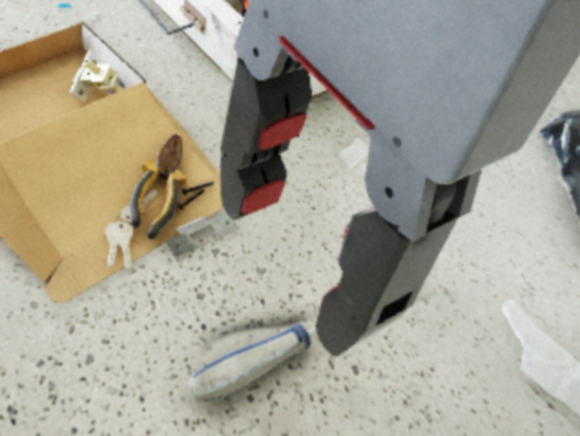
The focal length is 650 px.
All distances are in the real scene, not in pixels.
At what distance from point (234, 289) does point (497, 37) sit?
443 millimetres

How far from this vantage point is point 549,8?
21.6 centimetres

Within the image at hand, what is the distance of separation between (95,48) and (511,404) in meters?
0.610

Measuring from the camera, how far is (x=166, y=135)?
724 millimetres

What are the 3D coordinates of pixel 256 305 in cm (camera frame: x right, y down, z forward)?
(-3.4, 8.2, 63.0)

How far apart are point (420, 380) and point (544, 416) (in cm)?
11.0

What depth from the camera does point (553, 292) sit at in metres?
0.706

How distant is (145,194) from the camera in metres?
0.680

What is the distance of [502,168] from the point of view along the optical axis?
31.97 inches

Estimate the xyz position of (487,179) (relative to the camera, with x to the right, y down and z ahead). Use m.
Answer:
(0.234, -0.048, 0.795)

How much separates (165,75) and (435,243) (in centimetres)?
55.5

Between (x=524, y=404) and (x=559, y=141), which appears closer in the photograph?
(x=524, y=404)

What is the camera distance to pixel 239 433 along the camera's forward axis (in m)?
0.554

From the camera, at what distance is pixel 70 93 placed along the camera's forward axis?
73.3cm

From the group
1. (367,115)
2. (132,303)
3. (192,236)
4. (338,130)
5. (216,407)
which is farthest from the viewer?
(338,130)

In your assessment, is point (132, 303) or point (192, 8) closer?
point (132, 303)

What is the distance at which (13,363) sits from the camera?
1.805ft
